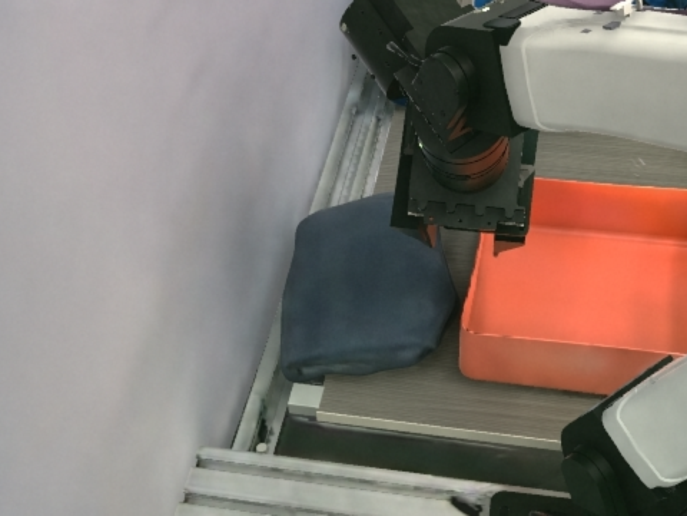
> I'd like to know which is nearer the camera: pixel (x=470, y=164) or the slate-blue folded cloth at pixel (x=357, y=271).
Pixel (x=470, y=164)
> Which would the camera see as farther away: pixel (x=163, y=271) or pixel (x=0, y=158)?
Pixel (x=163, y=271)
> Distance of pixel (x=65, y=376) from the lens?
52.0cm
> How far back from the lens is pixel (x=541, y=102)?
47.9cm
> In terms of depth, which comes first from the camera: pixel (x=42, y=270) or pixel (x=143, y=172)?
Pixel (x=42, y=270)
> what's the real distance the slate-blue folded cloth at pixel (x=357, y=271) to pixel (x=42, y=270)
38.1cm
